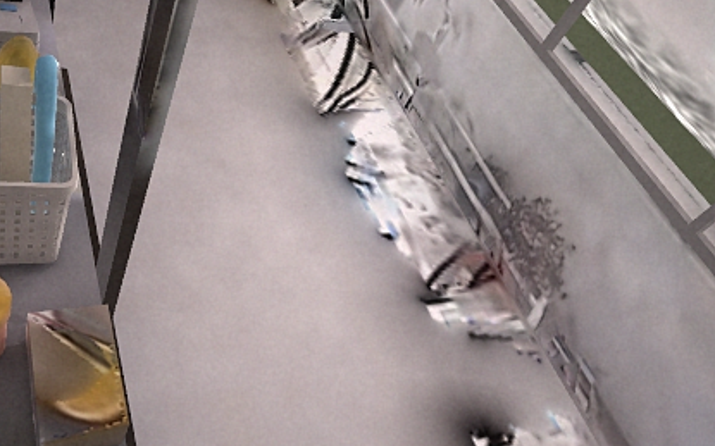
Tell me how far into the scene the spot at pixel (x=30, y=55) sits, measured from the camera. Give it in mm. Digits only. 648
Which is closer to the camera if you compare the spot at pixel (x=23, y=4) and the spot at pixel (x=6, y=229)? spot at pixel (x=6, y=229)
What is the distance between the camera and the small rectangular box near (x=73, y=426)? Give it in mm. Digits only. 460
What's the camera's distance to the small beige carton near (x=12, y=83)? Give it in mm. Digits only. 485
